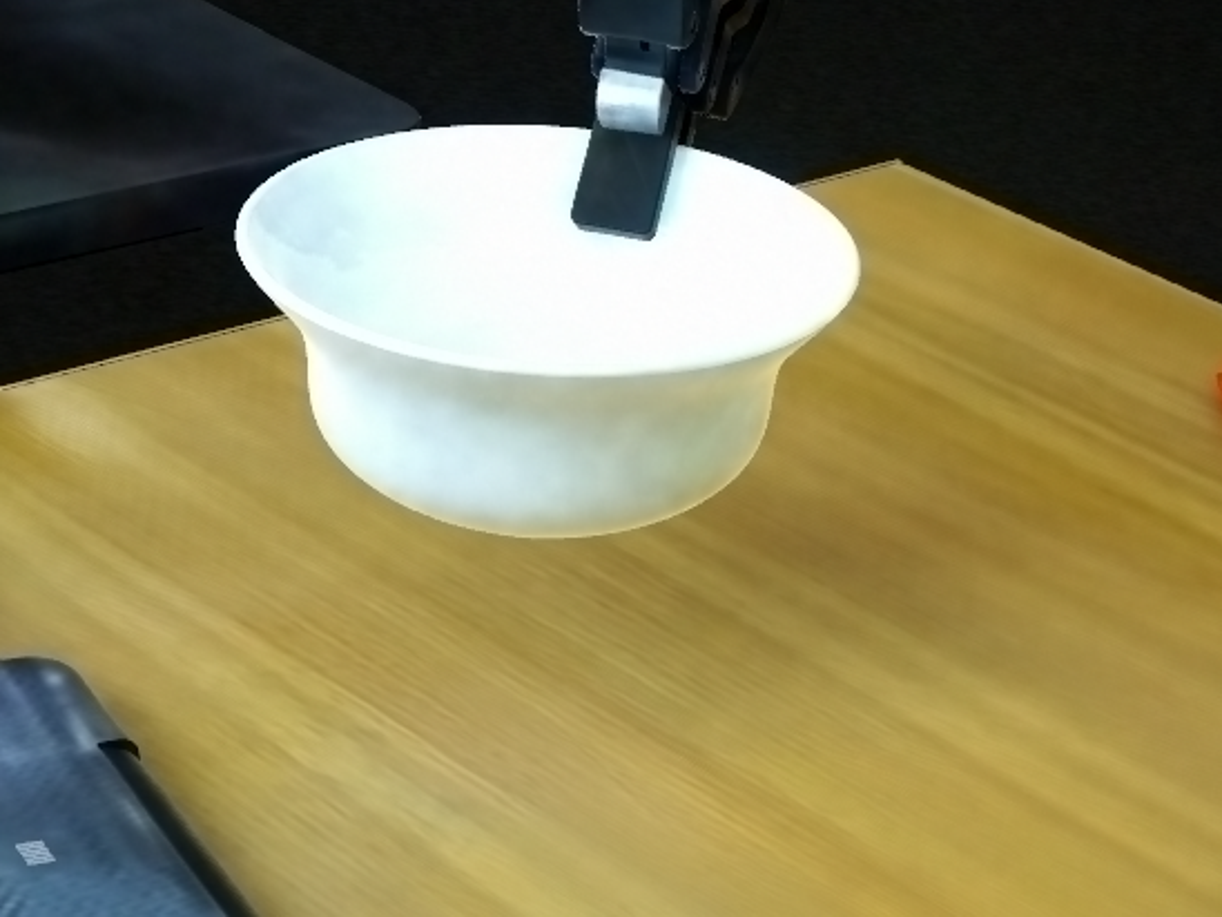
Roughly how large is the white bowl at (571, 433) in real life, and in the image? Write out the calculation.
Physical span ≈ 11.9 cm
Edge pixels: (301, 331), (820, 331)
Apparent span = 820 − 301 = 519 px
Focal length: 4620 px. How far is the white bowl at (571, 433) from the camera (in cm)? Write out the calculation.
Distance from the camera = focal length × physical span ÷ apparent span = 4620 × 11.9 ÷ 519 = 105.9 cm
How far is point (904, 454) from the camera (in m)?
1.252
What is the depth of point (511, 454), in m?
1.058
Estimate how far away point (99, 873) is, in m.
0.980
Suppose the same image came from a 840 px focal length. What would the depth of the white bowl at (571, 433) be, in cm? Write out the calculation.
Distance from the camera = focal length × physical span ÷ apparent span = 840 × 11.9 ÷ 519 = 19.3 cm
